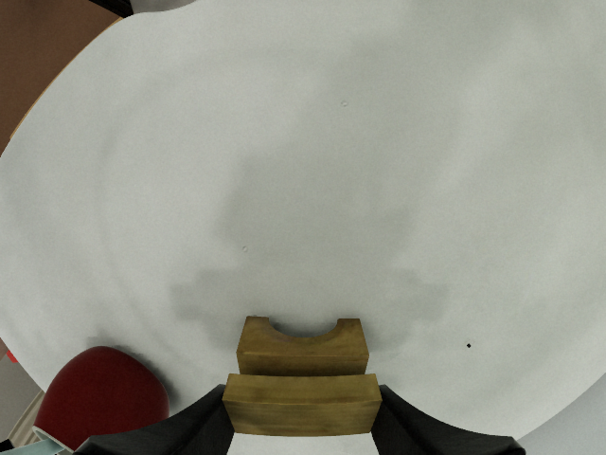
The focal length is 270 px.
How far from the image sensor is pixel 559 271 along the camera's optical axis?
0.422 feet

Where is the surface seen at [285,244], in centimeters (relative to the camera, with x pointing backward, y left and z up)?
(-12.2, 0.8, -0.7)

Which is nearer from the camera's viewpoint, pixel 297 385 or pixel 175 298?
pixel 297 385

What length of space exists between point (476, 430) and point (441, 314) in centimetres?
21.7

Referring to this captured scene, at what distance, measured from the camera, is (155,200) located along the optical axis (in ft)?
0.38

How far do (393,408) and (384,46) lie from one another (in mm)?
140

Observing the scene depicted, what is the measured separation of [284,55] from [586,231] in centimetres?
22.6

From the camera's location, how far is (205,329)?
0.14 meters

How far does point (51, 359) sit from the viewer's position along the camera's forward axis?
169 mm

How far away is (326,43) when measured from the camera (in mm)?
93

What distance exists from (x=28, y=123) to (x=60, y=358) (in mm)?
215

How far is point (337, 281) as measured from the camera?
0.13 m

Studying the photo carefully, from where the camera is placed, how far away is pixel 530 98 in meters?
0.10

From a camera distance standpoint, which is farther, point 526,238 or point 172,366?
point 172,366

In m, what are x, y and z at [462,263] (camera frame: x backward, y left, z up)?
(-0.125, -0.084, -0.019)

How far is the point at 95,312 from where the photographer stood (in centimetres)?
14.1

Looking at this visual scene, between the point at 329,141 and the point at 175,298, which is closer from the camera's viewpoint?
the point at 329,141

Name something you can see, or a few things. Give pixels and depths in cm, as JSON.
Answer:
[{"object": "wooden block", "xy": [288, 411], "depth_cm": 8.6}]
